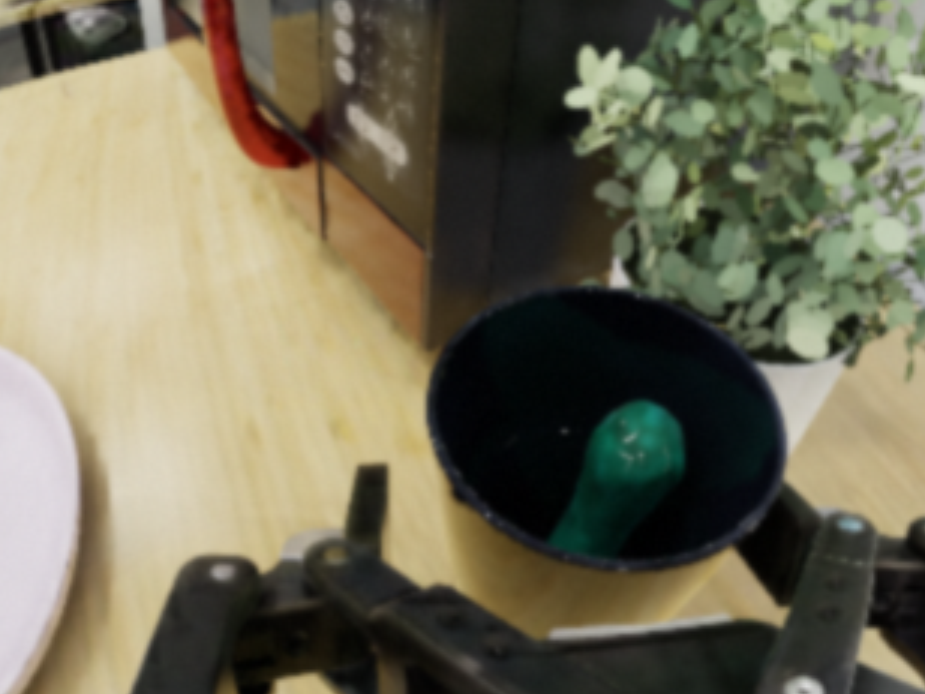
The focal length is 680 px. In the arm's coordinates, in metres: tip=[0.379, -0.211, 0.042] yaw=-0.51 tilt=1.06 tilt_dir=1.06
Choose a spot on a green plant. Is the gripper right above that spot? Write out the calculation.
Green plant: at (731, 268)
Where the gripper would land: (535, 557)
Offset right in the image: about 0.045 m
Offset up in the image: about 0.032 m
Image right, in the arm's axes = (cos(yaw), sin(yaw)) = (cos(-0.51), sin(-0.51)) = (0.873, -0.488)
Image up, in the arm's axes = (-sin(yaw), cos(yaw)) = (0.488, 0.873)
Move = offset right * image right + offset up * image up = 0.045 * (0.873, -0.488) + 0.032 * (0.488, 0.873) = (0.055, 0.006) m
New position = tip + move = (0.379, -0.211) + (0.055, 0.006) = (0.434, -0.205) m
Distance to move = sqrt(0.055^2 + 0.006^2) = 0.055 m
Lined up (within 0.02 m)? 0.055 >= 0.02, so no
